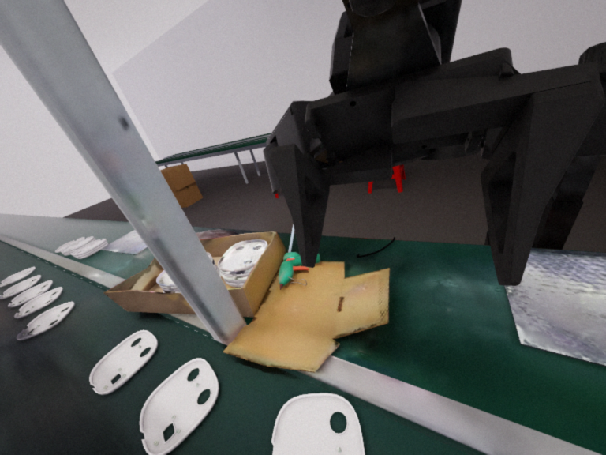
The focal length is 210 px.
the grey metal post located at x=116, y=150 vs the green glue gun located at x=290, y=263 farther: The green glue gun.
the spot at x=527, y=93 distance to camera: 84 millimetres.
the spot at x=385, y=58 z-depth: 103 millimetres.
